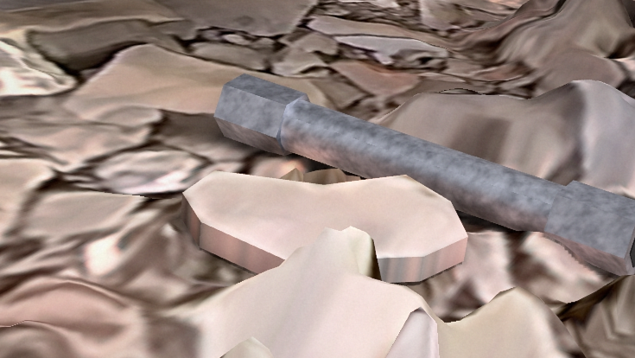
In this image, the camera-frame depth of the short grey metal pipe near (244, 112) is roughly 45 cm.
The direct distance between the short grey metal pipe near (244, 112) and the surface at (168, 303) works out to 10 cm.
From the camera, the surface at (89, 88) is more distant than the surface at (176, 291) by 12 cm.
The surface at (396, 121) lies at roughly 47 cm from the camera.
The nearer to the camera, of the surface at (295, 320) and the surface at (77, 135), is the surface at (295, 320).
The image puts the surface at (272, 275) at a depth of 35 cm.
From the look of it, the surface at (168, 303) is 36 cm from the camera.
